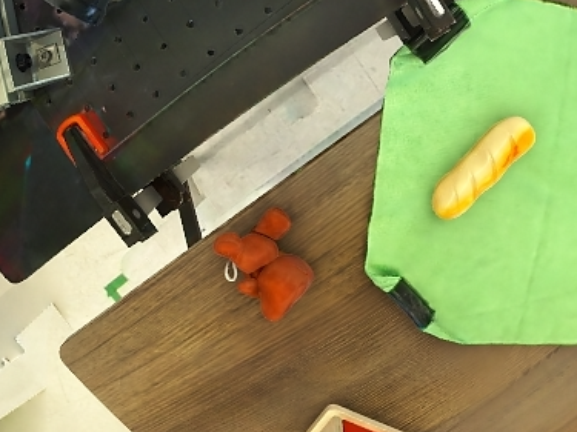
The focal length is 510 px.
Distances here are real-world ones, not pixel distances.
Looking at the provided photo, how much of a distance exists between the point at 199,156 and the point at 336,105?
32.2 cm

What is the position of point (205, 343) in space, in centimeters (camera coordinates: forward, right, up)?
(43.1, -7.3, -11.2)

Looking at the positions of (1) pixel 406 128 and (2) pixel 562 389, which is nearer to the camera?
(1) pixel 406 128

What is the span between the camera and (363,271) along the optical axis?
1.330 feet

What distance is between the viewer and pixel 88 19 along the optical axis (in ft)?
0.998

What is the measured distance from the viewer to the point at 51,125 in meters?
0.364

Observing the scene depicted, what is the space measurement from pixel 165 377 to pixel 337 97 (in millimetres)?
767

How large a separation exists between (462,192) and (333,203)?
0.324ft

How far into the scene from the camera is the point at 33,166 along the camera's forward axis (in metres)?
0.387

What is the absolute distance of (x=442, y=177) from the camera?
0.372 metres

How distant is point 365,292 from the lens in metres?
0.411

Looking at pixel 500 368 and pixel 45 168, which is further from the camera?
pixel 500 368

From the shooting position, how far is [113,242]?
1179mm

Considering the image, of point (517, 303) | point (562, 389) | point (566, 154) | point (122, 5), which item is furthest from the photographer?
point (562, 389)

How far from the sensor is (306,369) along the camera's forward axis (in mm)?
435

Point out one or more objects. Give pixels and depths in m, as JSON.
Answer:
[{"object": "orange plush toy", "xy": [262, 257], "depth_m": 0.371}, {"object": "yellow bread roll", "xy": [479, 176], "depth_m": 0.352}]

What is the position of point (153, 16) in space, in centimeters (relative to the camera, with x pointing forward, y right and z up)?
(33.7, -10.0, 14.1)

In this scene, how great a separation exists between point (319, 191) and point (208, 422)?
250 mm
